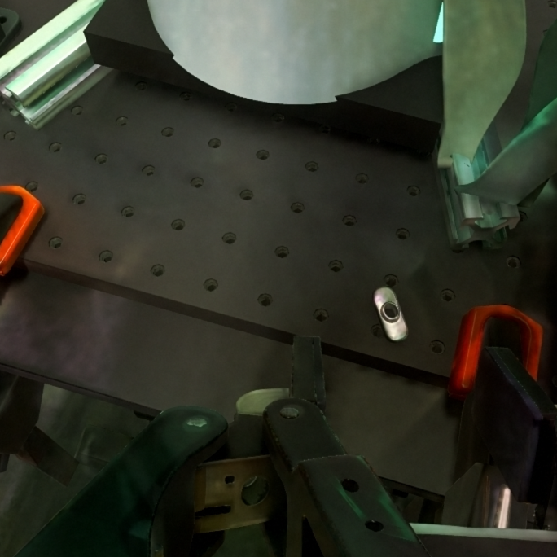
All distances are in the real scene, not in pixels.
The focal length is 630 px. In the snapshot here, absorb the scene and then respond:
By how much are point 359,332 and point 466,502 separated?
0.081 metres

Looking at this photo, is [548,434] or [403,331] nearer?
[548,434]

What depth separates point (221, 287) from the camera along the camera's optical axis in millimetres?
277

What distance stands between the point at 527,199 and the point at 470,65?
0.061 metres

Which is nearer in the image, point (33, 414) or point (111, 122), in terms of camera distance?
point (111, 122)

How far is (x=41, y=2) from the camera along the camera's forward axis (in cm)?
38.6

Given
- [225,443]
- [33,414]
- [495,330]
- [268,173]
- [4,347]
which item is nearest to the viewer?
[225,443]

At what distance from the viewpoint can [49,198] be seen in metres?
0.302

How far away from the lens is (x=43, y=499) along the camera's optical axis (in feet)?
3.471

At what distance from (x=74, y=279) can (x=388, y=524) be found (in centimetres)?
23.2

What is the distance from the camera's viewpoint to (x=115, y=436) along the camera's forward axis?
1002 mm

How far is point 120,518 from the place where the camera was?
3.59 inches

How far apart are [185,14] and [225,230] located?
0.094 meters

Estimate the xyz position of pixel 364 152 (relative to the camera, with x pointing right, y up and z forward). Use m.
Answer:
(0.043, 0.062, 0.312)

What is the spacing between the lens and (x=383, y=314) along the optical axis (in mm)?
264

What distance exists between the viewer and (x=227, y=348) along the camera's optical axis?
0.907 feet

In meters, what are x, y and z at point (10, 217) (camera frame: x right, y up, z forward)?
(-0.119, 0.027, 0.281)

